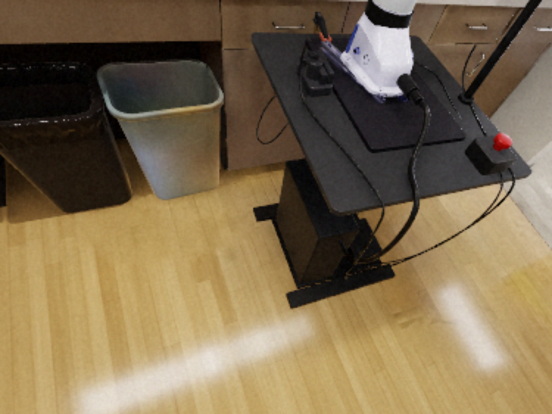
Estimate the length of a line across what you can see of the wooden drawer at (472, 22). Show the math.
Actual size ~ 16.3 cm
Edge pixels: (472, 5), (472, 42)
Size in pixels = 42 - 5 = 37 px
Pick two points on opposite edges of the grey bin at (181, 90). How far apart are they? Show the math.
Actual size ~ 55.3 cm
Edge pixels: (159, 60), (166, 200)
Size in pixels = sqrt((166 - 159)**2 + (200 - 60)**2) = 140 px
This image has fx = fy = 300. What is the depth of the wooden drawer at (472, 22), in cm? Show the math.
Depth = focal length * actual size / size in pixels = 300 * 16.3 / 37 = 132.2 cm
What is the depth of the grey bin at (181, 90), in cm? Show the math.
Depth = focal length * actual size / size in pixels = 300 * 55.3 / 140 = 118.5 cm
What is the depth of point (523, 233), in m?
1.841
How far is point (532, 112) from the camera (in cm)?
180.5
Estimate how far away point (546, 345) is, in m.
1.510
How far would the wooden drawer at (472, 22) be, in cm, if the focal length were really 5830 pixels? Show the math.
Depth = focal length * actual size / size in pixels = 5830 * 16.3 / 37 = 2568.4 cm
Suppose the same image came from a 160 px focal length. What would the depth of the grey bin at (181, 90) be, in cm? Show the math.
Depth = focal length * actual size / size in pixels = 160 * 55.3 / 140 = 63.2 cm
